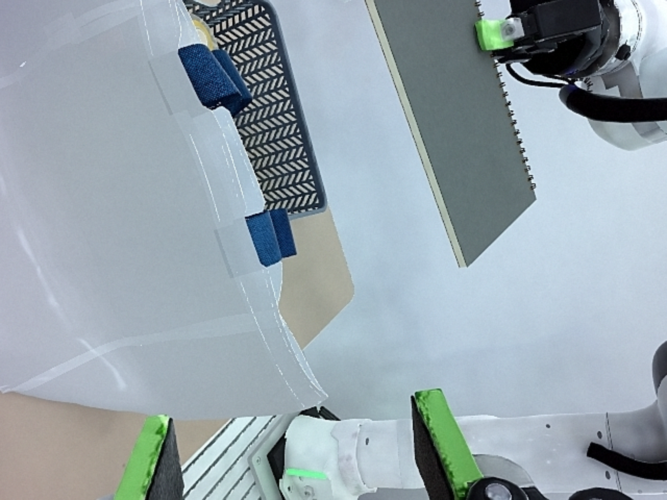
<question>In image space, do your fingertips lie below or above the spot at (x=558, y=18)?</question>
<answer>below</answer>
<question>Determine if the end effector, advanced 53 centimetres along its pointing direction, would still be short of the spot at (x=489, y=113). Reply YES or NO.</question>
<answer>NO</answer>
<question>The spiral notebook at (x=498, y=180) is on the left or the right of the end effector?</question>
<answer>right</answer>
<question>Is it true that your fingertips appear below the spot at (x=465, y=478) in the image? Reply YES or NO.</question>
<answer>NO</answer>
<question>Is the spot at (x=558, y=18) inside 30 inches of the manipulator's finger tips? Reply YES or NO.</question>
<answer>YES</answer>
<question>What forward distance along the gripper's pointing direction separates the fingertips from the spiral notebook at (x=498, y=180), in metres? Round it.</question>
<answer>0.28 metres</answer>
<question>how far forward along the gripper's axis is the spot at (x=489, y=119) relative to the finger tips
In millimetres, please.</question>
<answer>296 millimetres</answer>
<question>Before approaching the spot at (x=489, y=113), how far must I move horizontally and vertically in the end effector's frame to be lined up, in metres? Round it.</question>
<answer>right by 0.17 metres / up by 0.07 metres</answer>
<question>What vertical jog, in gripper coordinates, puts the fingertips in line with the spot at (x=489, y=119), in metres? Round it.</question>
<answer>up by 0.06 metres</answer>
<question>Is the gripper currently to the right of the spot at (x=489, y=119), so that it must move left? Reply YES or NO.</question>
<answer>NO</answer>
